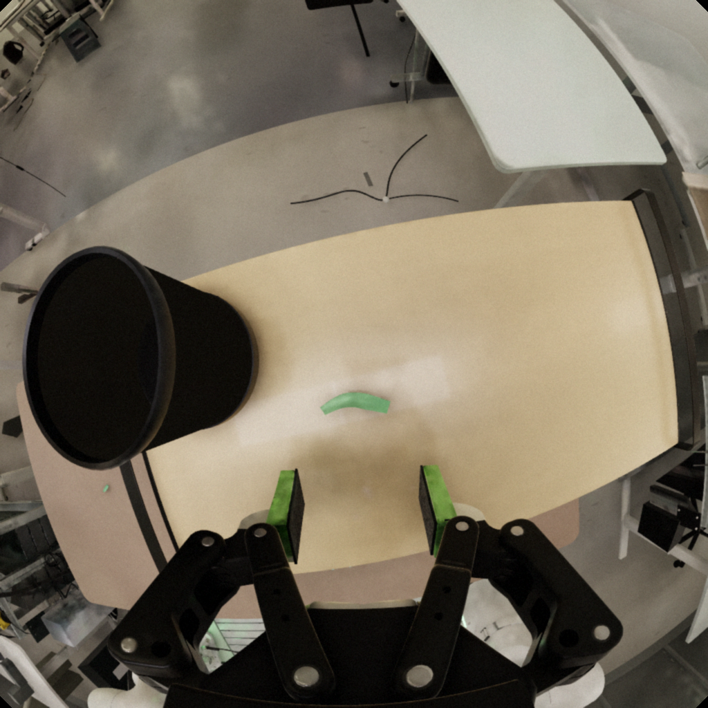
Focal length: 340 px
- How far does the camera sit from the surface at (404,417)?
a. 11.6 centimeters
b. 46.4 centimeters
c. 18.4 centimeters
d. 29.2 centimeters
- c. 18.4 centimeters
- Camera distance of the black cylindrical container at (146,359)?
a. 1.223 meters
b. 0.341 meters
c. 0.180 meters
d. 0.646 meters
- c. 0.180 meters
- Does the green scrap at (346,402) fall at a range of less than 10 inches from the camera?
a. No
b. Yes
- b. Yes
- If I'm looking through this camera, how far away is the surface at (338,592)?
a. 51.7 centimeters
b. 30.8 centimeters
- a. 51.7 centimeters
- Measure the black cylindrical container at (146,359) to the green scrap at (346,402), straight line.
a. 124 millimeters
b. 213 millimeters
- a. 124 millimeters
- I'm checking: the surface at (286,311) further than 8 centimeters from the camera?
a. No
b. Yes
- b. Yes
